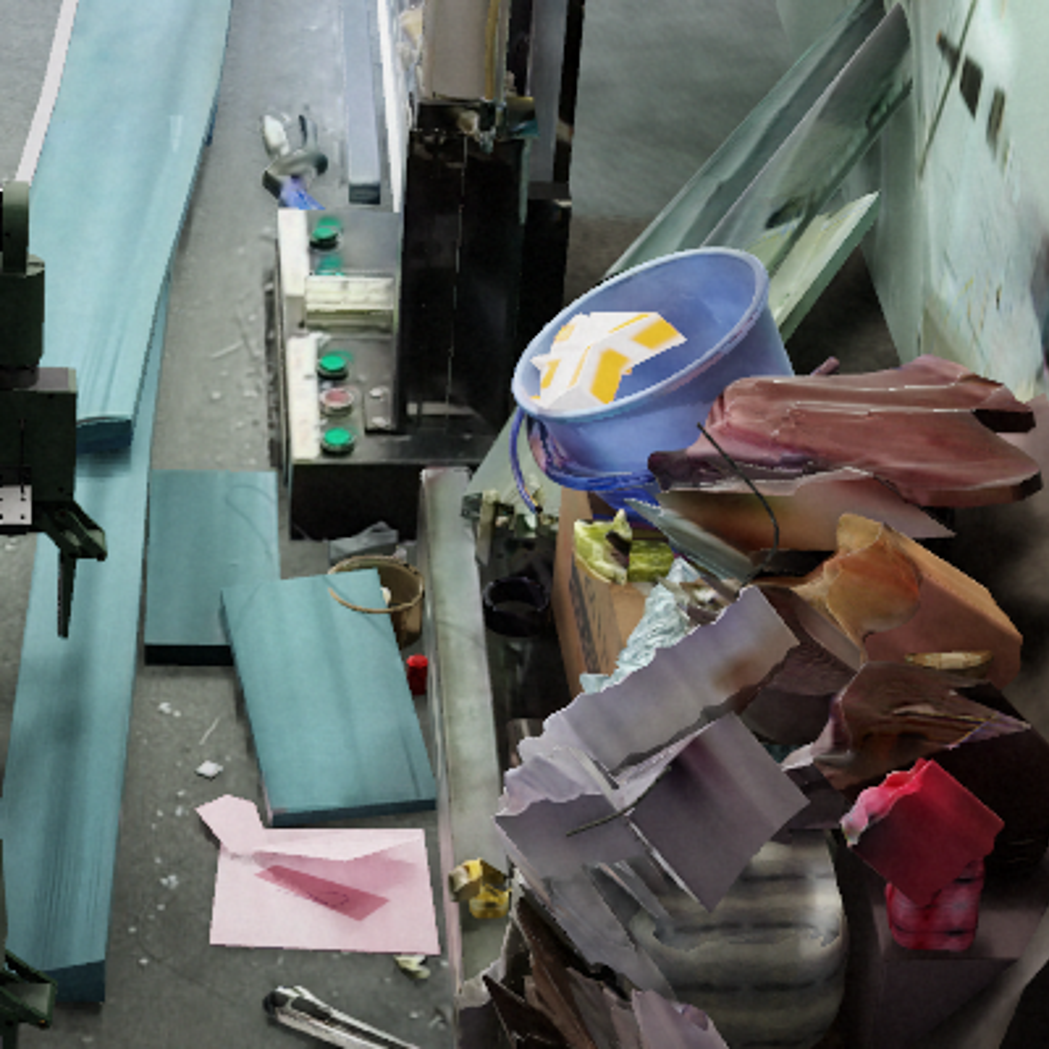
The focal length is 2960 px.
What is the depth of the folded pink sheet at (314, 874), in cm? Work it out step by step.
Real size ≈ 15.4 cm
Endpoints: (218, 870), (429, 880)
Size in pixels = sqrt((429 - 218)^2 + (880 - 870)^2) = 211 px
Distance = focal length * real size / size in pixels = 2960 * 15.4 / 211 = 216.0 cm
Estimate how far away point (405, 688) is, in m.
2.347
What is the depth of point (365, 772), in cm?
227.2
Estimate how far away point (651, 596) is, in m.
2.093
